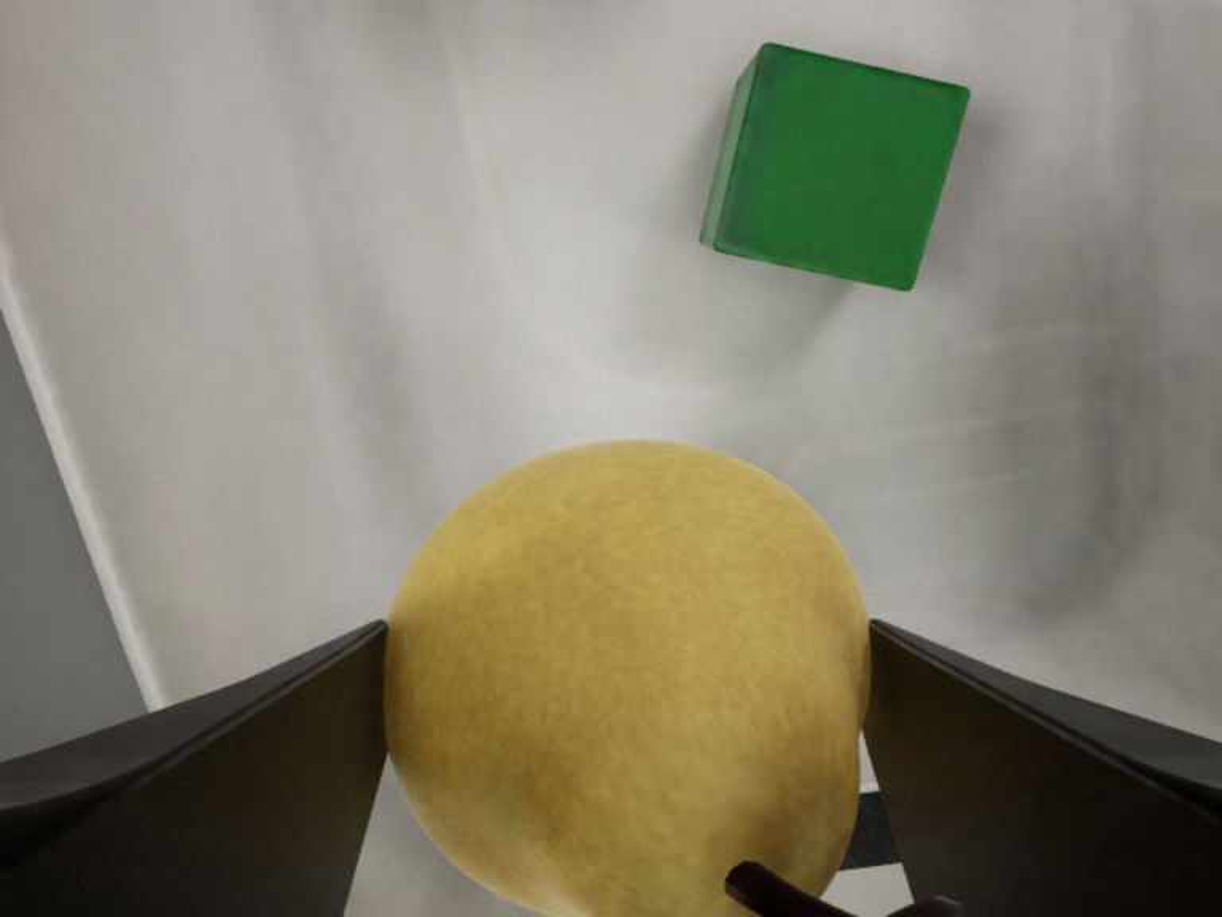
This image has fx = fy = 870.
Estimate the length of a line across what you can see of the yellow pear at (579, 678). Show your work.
Physical size ~ 6.3 cm
Endpoints: (383, 678), (870, 678)
Apparent size = 870 - 383 = 487 px
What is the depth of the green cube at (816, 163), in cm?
17.0
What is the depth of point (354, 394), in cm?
20.5
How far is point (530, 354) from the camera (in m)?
0.211
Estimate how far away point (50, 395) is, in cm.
12.1
